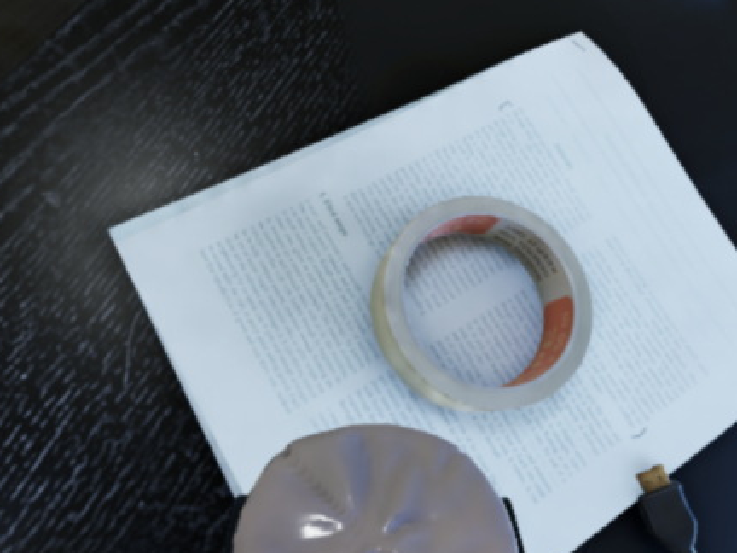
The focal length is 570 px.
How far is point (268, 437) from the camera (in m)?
0.240
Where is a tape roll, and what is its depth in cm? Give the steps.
Location: (557, 345)
Opposite edges: (370, 304), (591, 304)
Size in the image = 591 - 370 = 221 px
Actual size ≈ 9.8 cm
Distance = focal length * actual size / size in the image = 570 * 9.8 / 221 = 25.3 cm
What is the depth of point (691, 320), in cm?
29.0
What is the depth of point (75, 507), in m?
0.226
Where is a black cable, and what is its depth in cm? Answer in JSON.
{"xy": [667, 500], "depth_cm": 25.5}
